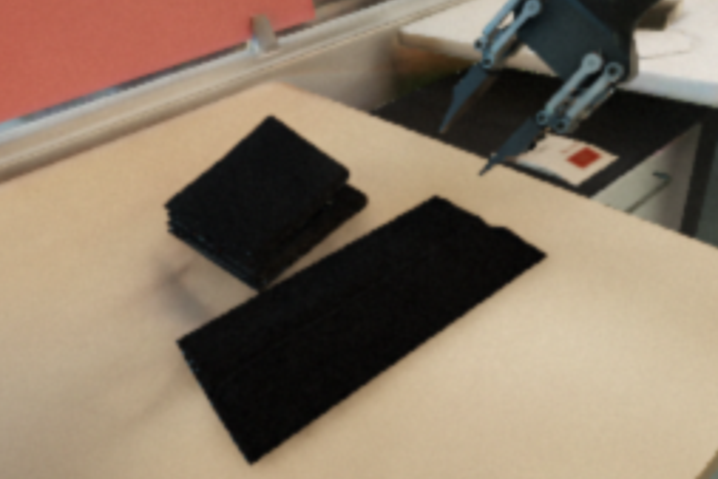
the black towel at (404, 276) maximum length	30.6 cm
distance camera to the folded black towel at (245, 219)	54.8 cm
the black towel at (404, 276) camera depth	47.7 cm
